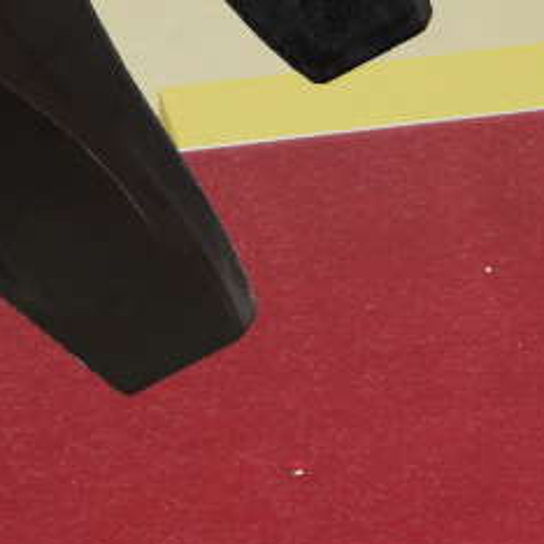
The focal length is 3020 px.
What distance separates the spot at (459, 101) from the camera? [m] Its depth is about 1.85m.
how far away is the spot at (324, 535) from the camera in this shot
[m] Looks like 0.64m.
Next: the spot at (359, 84) or the spot at (261, 180), which is closer to the camera? The spot at (261, 180) is the nearer one.
Okay, the spot at (182, 108) versus the spot at (182, 233): which one's closer to the camera? Going with the spot at (182, 233).
